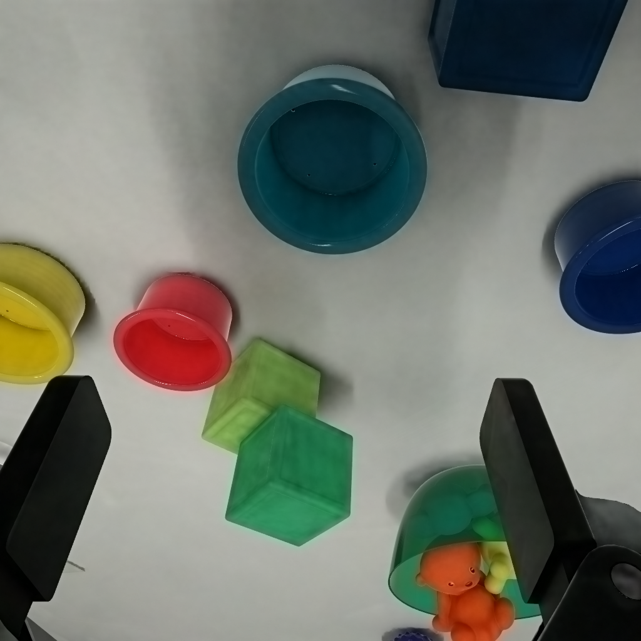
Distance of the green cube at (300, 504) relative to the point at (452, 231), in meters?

roughly 0.173 meters

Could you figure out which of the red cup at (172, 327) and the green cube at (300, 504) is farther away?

the red cup

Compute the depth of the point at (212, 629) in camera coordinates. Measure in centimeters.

roughly 77.2 centimeters

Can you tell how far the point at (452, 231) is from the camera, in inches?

roughly 11.8 inches

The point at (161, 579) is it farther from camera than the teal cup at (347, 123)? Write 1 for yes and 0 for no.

1

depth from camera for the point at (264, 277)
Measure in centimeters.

roughly 33.0 centimeters

